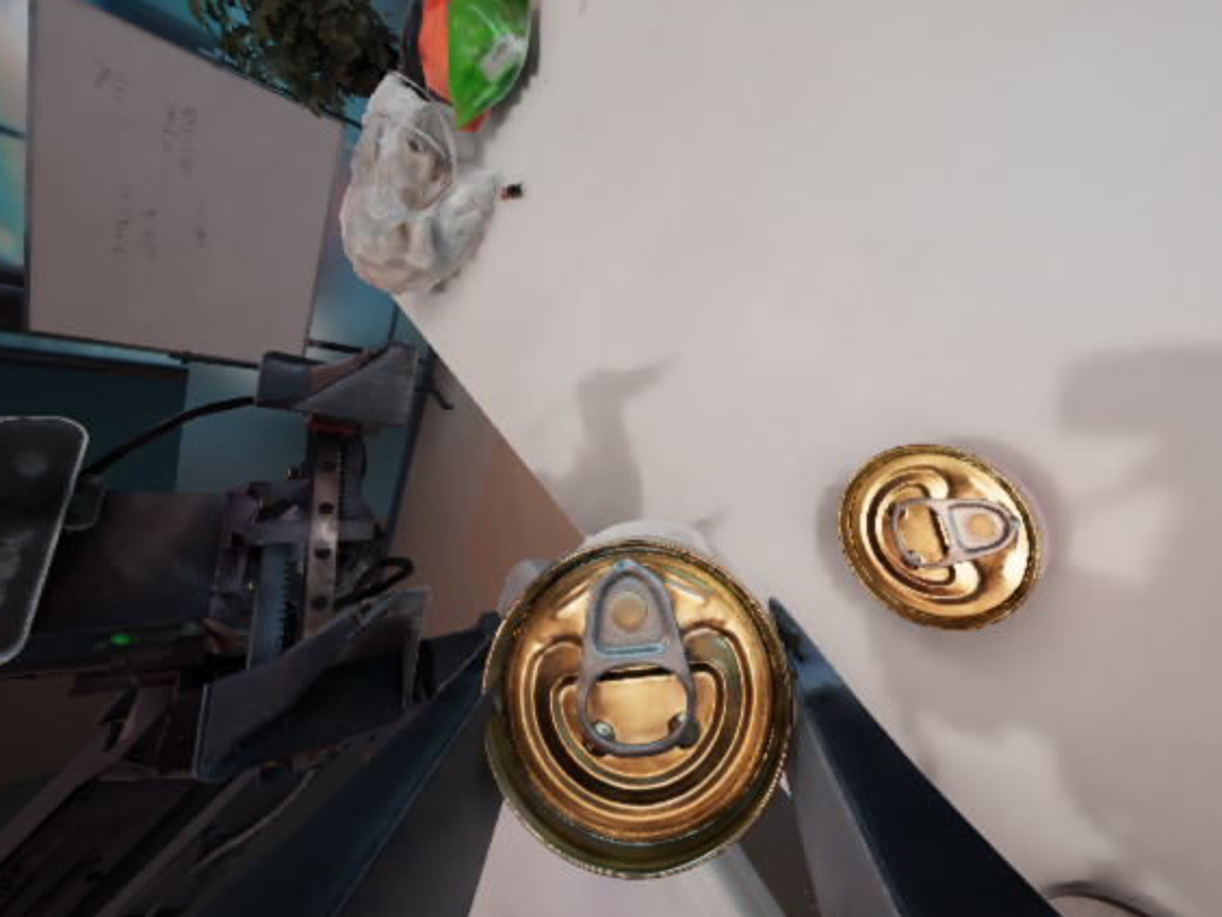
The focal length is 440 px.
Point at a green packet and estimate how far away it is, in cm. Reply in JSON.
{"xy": [488, 27], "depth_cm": 45.9}
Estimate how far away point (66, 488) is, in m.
0.146
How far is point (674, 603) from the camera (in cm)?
8.2
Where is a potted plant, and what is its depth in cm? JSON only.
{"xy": [297, 18], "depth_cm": 55.7}
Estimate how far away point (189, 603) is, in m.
0.170
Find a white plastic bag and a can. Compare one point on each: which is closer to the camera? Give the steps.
White plastic bag: pixel (391, 226), depth ≈ 52.1 cm
Can: pixel (657, 660), depth ≈ 7.9 cm
Comparison: 7.9 < 52.1
Answer: can
